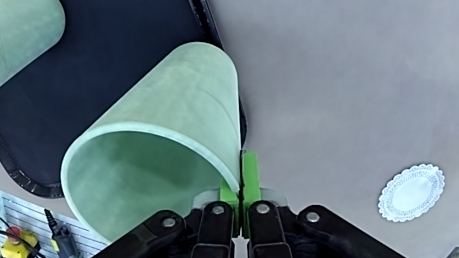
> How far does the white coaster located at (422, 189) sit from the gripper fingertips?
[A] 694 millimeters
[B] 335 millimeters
[B] 335 millimeters
